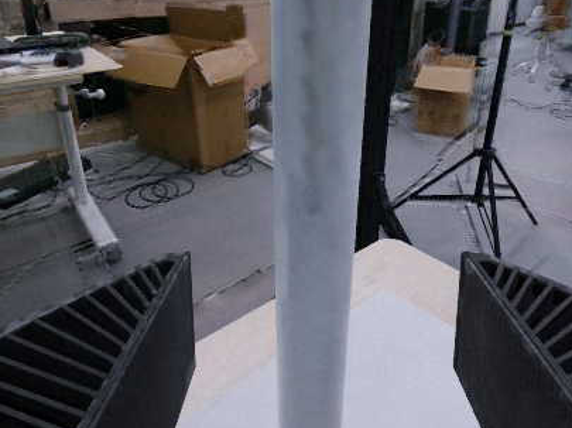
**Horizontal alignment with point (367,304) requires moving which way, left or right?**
Right

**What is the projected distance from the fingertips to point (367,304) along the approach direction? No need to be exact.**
13 inches

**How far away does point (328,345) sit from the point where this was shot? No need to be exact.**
5 inches

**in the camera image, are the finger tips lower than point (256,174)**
Yes

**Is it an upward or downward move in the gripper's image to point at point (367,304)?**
Down

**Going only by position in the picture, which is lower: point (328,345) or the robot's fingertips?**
Point (328,345)

